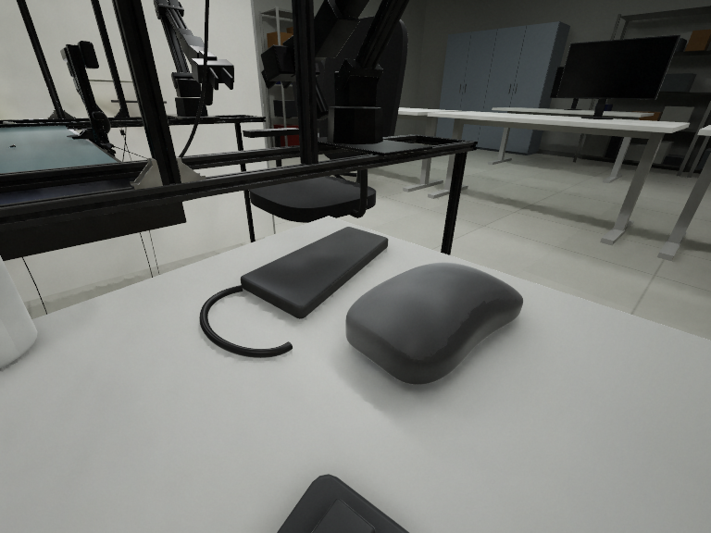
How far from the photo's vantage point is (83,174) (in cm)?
45.5

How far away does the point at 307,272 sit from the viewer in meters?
0.251

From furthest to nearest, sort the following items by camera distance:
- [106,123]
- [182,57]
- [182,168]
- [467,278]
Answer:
1. [182,57]
2. [106,123]
3. [182,168]
4. [467,278]

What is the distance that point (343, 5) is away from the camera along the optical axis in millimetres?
594

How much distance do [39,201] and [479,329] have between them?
40.0cm

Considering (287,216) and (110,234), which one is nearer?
(110,234)

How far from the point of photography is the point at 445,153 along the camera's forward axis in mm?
721

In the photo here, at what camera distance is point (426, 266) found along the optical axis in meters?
0.204

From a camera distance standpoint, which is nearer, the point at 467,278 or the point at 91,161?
the point at 467,278

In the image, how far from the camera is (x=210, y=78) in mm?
1056

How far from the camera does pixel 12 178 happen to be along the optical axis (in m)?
0.406

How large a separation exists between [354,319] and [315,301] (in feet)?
0.172

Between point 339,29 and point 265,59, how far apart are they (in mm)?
198

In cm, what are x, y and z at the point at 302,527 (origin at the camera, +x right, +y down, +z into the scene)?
(-1.6, 7.7, 9.8)

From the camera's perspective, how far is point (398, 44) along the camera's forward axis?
1.225m

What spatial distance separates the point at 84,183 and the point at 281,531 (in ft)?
1.742

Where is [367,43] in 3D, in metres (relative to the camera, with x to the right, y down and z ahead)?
(0.021, -0.397, 0.595)
